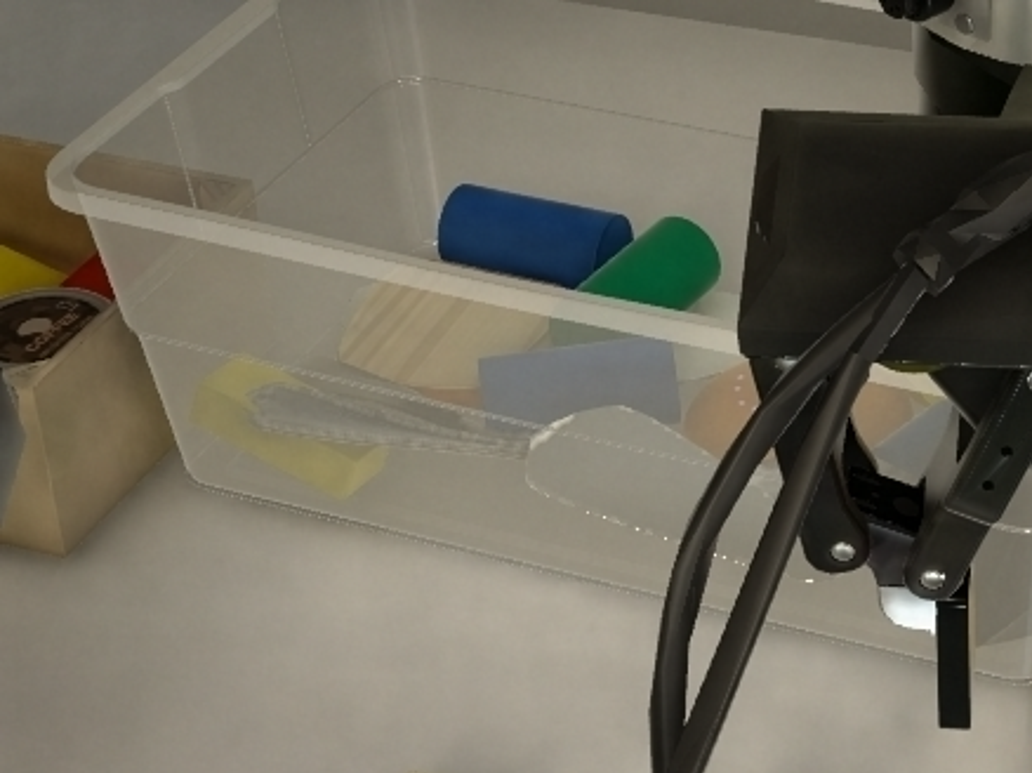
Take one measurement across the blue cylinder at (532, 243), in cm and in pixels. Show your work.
Real span ≈ 2.7 cm
Endpoints: (526, 277), (542, 198)
Span in the image = √((542 - 526)² + (277 - 198)²) = 81 px
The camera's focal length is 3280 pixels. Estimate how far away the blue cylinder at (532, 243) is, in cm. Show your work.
Depth = focal length × real span / span in the image = 3280 × 2.7 / 81 = 109.3 cm
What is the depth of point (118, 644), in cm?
96.1
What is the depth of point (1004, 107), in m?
0.55
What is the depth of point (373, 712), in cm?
93.0
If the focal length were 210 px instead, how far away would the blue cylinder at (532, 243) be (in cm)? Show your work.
Depth = focal length × real span / span in the image = 210 × 2.7 / 81 = 7.0 cm
